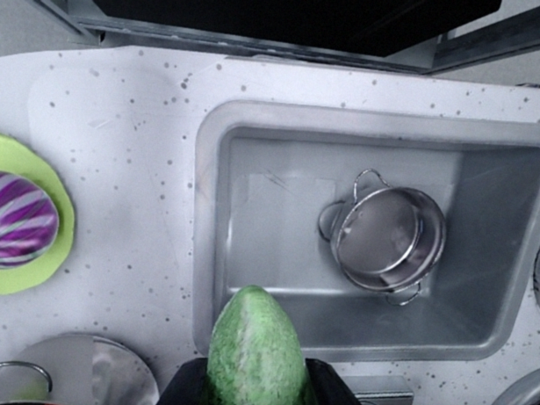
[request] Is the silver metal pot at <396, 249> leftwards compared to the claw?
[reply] no
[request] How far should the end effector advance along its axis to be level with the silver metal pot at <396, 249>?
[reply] Along the tool axis, the silver metal pot at <396, 249> sits beyond the tool tip by 14.7 cm.
